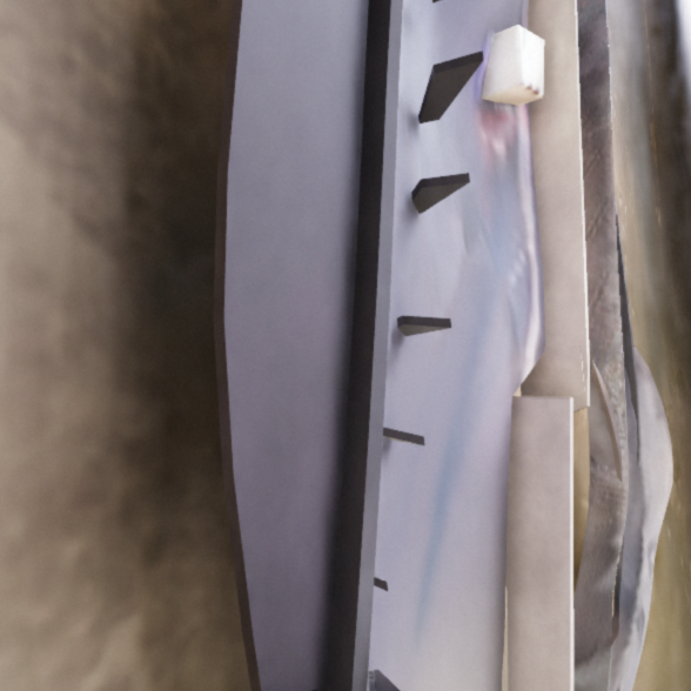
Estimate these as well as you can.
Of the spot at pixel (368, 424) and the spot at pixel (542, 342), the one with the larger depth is the spot at pixel (542, 342).
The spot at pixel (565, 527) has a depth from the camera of twenty-five centimetres.
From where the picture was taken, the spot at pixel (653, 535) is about thirty-seven centimetres away.
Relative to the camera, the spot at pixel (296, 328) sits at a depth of twelve centimetres.
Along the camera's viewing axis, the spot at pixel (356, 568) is twelve centimetres out.
